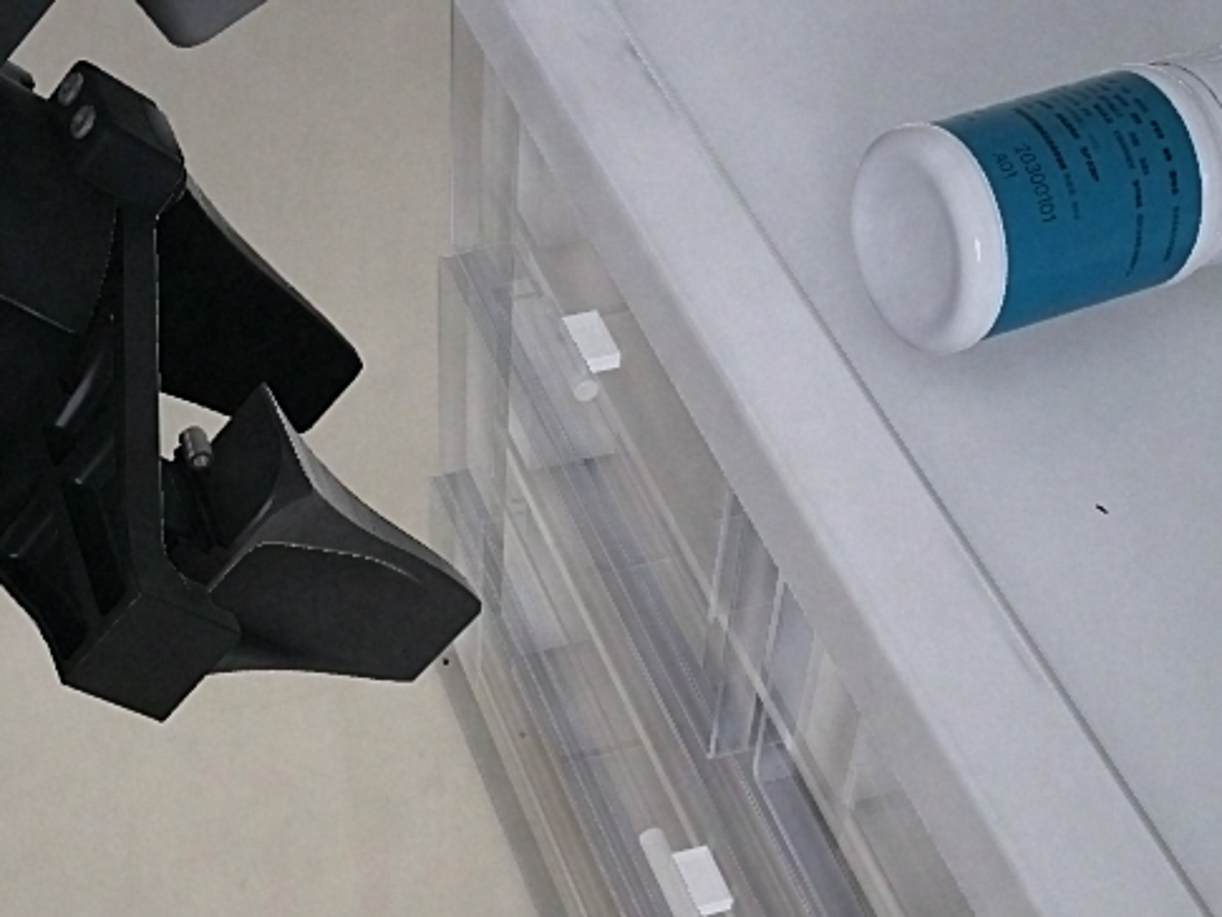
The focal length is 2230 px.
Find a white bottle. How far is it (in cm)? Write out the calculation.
Location: (1001, 172)
Endpoints: (1013, 98), (1078, 309)
Size in pixels = sqrt((1078 - 1013)^2 + (309 - 98)^2) = 221 px
Physical size: about 3.6 cm
Distance = focal length * physical size / size in pixels = 2230 * 3.6 / 221 = 36.3 cm
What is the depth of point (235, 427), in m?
0.353
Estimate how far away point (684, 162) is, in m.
0.408
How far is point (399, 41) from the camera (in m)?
0.851
